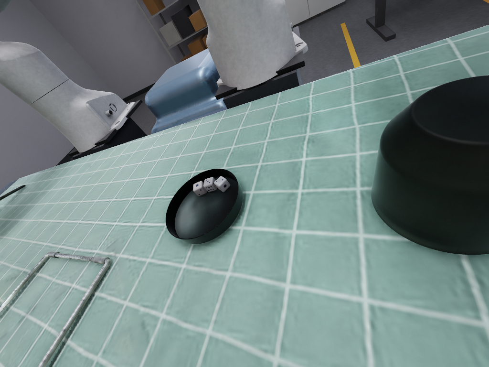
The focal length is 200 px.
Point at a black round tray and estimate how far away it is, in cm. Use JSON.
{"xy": [196, 224], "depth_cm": 19.9}
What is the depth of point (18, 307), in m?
0.239
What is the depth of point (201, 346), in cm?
13.3
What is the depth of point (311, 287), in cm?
12.8
